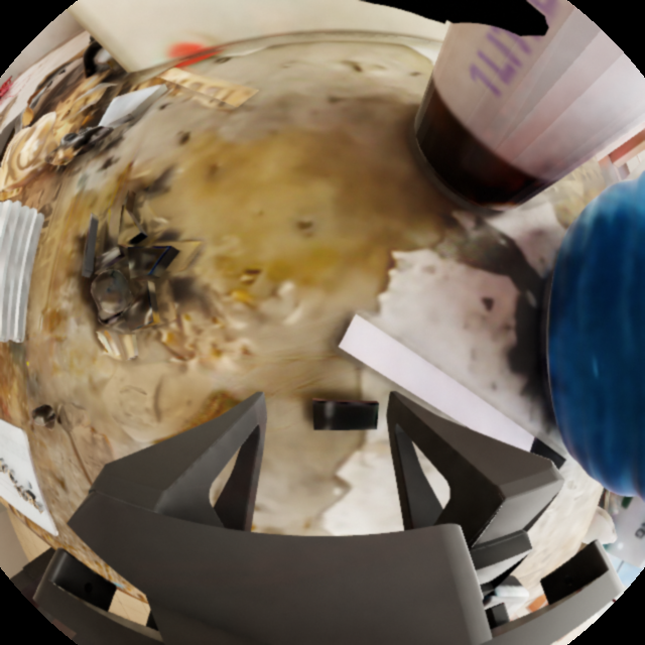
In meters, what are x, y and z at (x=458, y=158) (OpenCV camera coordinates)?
(0.069, -0.084, 0.114)

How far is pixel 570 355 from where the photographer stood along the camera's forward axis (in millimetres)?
97

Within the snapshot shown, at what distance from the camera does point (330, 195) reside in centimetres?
14.3

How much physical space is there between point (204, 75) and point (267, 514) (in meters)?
0.323

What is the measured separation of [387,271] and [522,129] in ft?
0.318

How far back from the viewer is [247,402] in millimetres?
95

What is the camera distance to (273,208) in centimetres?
14.3

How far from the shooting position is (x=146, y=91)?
143 mm

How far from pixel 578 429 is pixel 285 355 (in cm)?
16.1

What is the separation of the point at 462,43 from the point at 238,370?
186 mm

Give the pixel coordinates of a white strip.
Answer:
(412,365)

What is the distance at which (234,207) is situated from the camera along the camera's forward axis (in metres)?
0.143

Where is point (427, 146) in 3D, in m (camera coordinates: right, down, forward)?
(0.060, -0.100, 0.129)

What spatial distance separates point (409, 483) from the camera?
0.086m

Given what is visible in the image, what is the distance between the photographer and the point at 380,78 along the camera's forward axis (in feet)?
0.493

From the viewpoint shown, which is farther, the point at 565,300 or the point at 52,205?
the point at 52,205

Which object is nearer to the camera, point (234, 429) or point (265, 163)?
point (234, 429)
